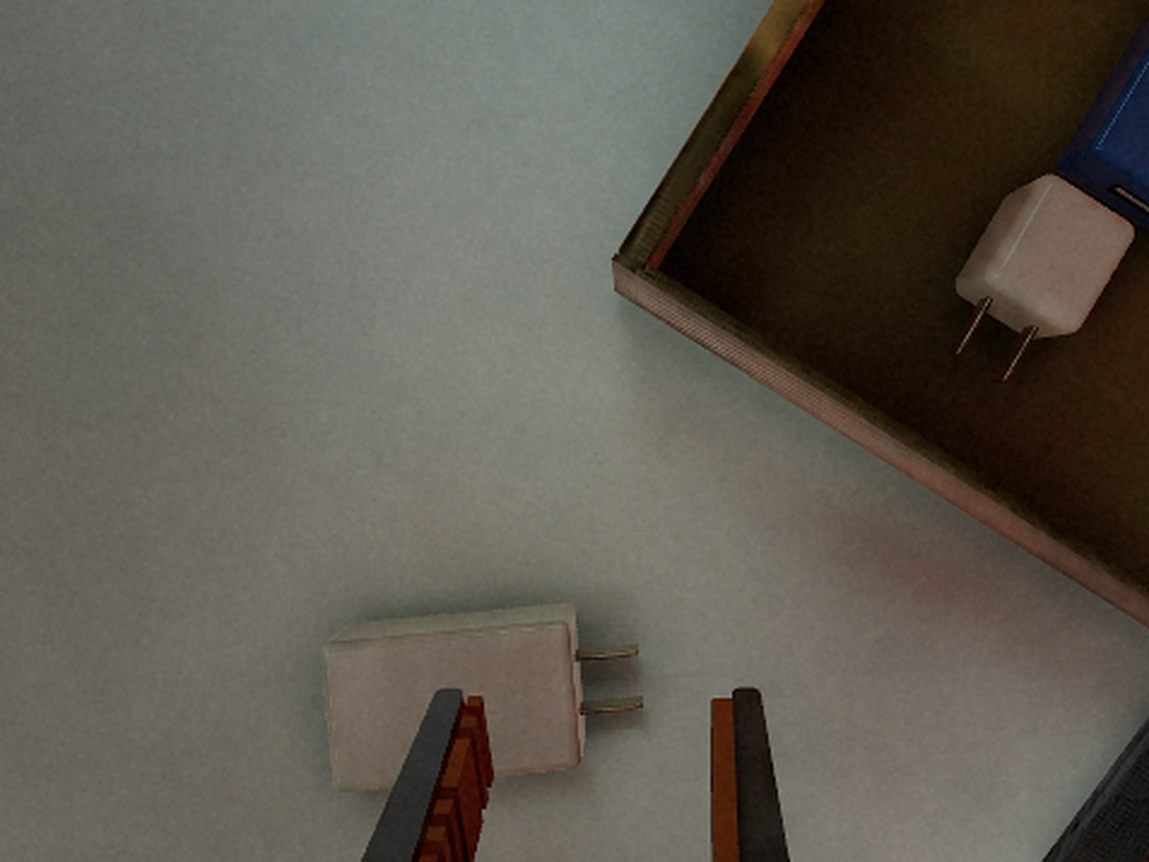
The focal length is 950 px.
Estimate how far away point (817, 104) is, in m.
0.231
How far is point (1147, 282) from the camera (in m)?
0.238
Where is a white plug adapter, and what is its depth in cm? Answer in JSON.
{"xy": [1049, 246], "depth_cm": 21.0}
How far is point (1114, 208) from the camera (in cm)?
23.7
